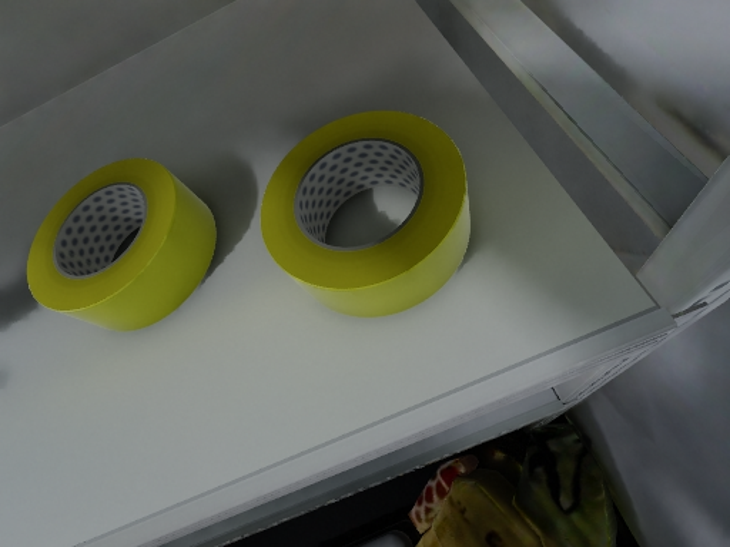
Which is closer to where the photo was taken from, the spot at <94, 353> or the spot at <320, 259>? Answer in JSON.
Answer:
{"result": "spot at <320, 259>"}
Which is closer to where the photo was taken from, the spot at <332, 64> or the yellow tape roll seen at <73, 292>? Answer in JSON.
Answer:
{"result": "yellow tape roll seen at <73, 292>"}
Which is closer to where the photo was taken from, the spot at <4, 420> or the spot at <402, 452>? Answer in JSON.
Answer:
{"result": "spot at <4, 420>"}
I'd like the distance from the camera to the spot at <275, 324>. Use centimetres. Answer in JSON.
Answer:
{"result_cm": 27.0}
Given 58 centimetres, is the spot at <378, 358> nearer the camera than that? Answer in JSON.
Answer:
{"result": true}
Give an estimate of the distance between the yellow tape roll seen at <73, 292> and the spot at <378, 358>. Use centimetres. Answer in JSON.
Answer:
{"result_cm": 20.9}
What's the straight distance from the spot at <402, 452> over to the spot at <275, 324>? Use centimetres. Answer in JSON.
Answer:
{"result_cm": 36.4}
